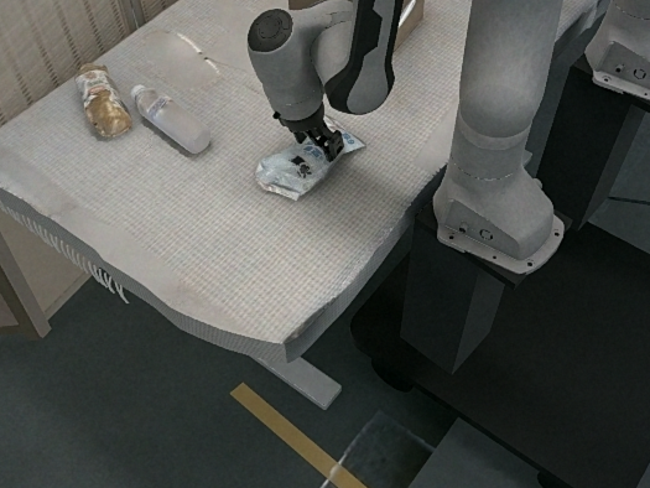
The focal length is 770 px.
- How far does the clear bottle located at [180, 122] lie from the point of view of this shot?
- 4.5 feet
- Estimate how far the spot at [417, 263] lies from the clear bottle located at [180, 122] in the physical scene.
- 1.7 feet
- Tell me the distance from the viewpoint to the spot at [467, 166].
- 3.8 feet
